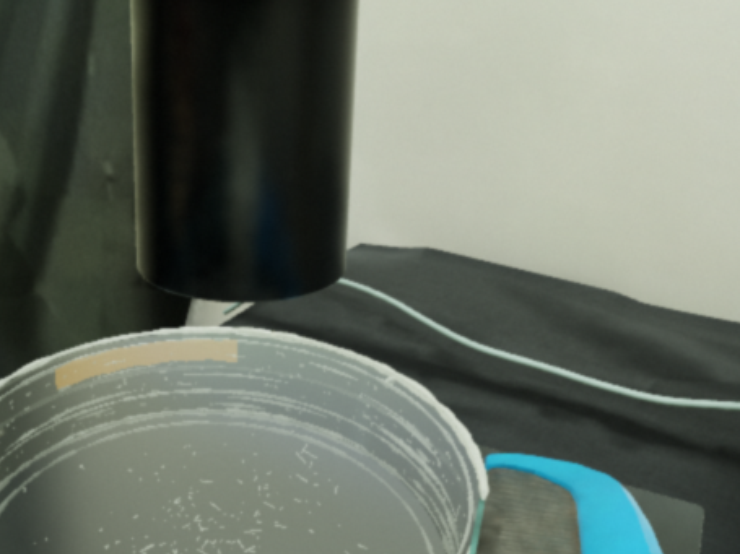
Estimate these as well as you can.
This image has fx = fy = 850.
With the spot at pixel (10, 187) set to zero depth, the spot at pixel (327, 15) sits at -923 mm.
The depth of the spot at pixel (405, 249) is 1046 mm.
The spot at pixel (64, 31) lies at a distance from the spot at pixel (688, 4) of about 680 mm.
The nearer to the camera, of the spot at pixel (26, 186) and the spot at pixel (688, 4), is the spot at pixel (688, 4).
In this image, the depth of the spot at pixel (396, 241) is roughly 1056 mm.
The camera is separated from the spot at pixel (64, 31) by 974 mm.
